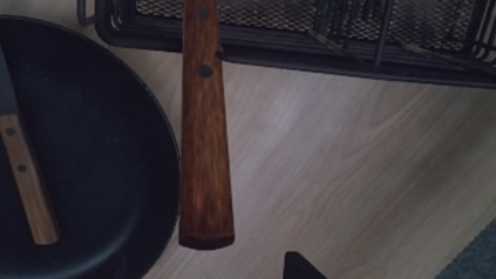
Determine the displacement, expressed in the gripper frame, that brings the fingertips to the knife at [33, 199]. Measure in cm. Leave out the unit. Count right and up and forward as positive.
(-11.4, -10.5, 18.5)
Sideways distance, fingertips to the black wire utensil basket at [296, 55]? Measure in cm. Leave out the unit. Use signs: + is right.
3.6
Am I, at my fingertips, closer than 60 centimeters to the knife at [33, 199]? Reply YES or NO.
YES.
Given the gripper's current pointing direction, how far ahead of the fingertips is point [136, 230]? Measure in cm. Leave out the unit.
19.1
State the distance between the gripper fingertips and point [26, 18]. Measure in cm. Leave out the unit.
22.1
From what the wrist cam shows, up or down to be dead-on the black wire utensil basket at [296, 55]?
up
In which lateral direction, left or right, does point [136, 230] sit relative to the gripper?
left
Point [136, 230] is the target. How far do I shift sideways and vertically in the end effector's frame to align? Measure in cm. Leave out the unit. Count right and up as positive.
(-4.8, -13.5)
